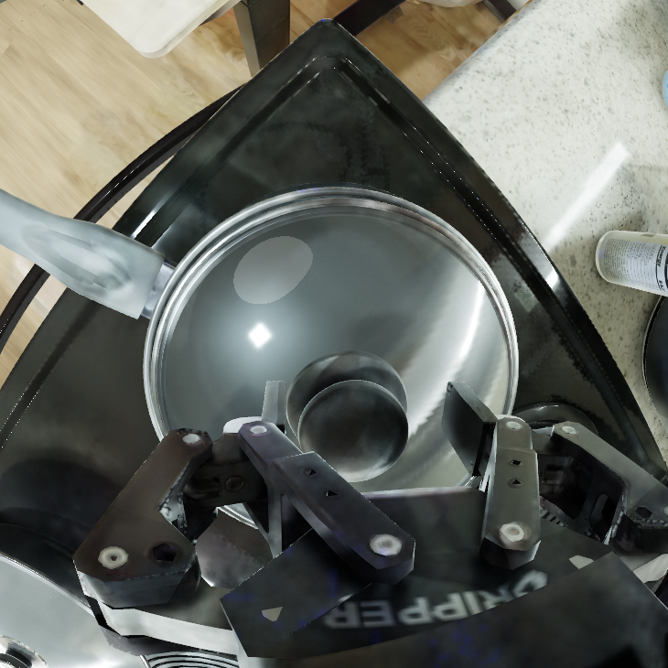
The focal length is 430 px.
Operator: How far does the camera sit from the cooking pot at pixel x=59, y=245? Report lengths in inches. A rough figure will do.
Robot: 7 in
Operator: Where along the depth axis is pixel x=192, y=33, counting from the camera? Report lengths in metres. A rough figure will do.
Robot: 0.99 m
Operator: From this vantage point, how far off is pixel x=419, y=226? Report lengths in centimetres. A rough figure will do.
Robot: 19 cm
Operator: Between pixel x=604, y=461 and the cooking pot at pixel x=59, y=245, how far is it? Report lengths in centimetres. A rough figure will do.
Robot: 23 cm
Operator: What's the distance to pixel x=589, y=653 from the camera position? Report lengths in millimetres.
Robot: 29 mm
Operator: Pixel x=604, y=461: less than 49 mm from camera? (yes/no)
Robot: no
